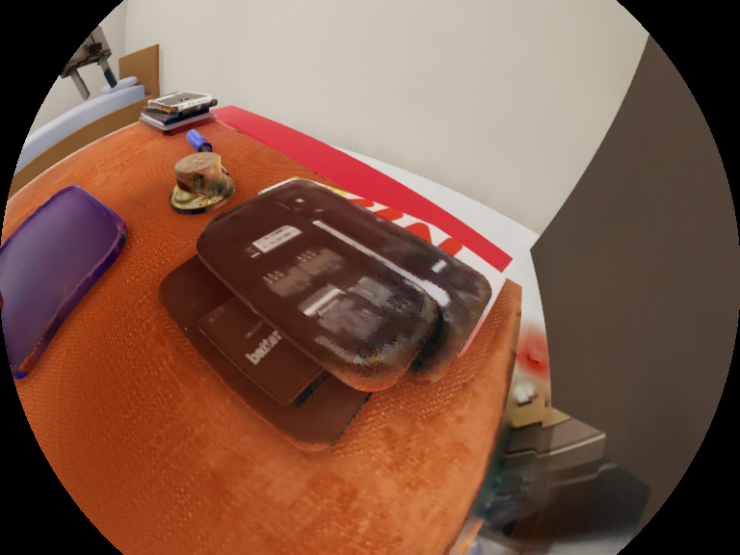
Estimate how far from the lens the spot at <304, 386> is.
8.9 cm.
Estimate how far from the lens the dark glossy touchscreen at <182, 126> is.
22.8 cm.
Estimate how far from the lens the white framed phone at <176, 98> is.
23.9 cm.
